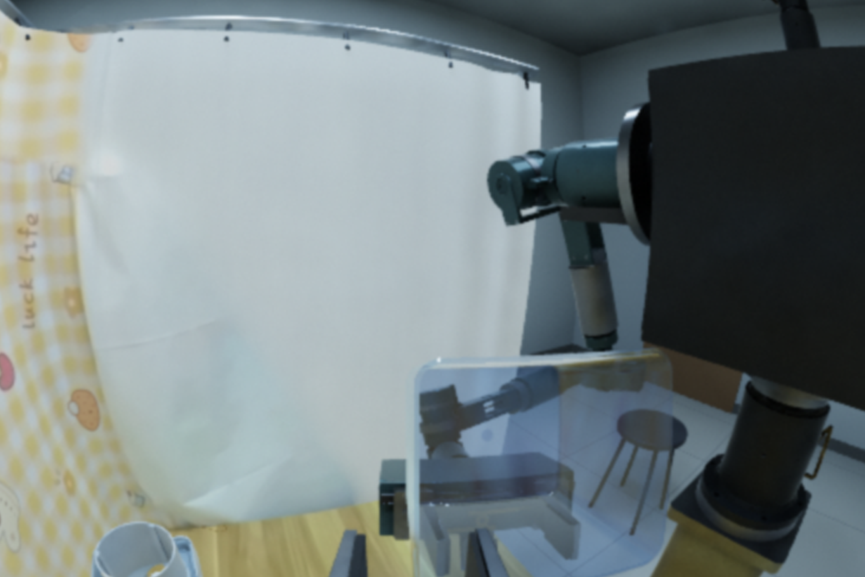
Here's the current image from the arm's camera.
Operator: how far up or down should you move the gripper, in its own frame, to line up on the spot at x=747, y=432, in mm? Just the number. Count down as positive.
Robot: 48
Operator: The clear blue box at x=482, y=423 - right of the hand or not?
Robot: yes
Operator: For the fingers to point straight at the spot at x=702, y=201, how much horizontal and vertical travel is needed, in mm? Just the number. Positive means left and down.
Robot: [-254, -160]
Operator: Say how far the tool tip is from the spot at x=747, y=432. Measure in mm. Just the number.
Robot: 348
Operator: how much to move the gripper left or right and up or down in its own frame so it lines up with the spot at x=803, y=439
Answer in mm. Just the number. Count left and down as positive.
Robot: [-347, 45]
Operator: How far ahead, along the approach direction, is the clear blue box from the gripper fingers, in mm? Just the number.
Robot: 133
